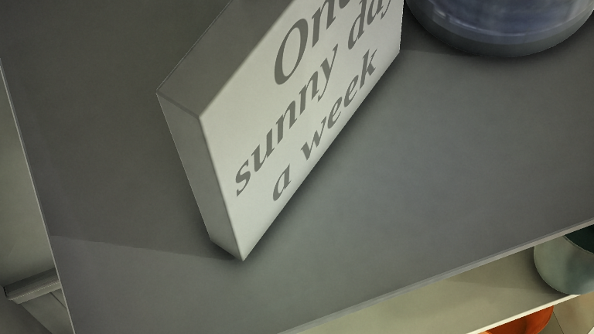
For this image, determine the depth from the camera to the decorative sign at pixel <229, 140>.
About 38.9cm.
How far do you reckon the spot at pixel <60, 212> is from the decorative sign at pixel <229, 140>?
About 15.7cm.
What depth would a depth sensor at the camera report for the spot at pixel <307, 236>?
About 50.1cm.
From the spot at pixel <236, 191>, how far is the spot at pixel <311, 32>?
About 7.5cm.
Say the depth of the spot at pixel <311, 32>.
About 40.4cm.
